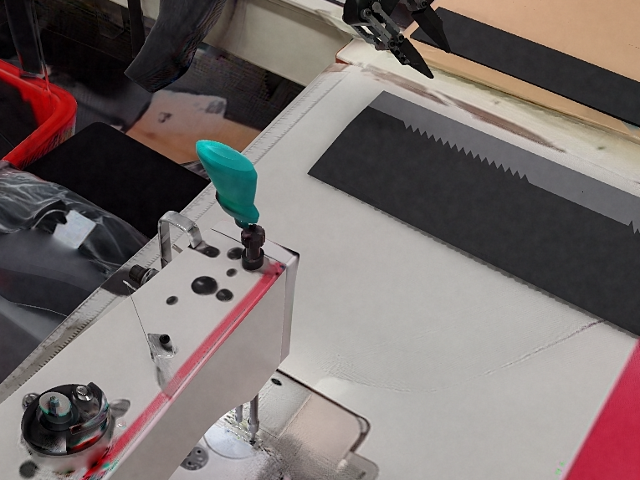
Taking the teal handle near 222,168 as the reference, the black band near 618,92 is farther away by 55.9 cm.
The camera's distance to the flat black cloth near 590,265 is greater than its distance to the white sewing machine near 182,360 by 36.0 cm.
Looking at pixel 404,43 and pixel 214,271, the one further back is pixel 404,43.
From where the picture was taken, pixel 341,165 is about 107.7 cm away.
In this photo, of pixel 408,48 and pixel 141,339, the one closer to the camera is pixel 141,339.
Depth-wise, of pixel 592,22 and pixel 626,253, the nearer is pixel 626,253.
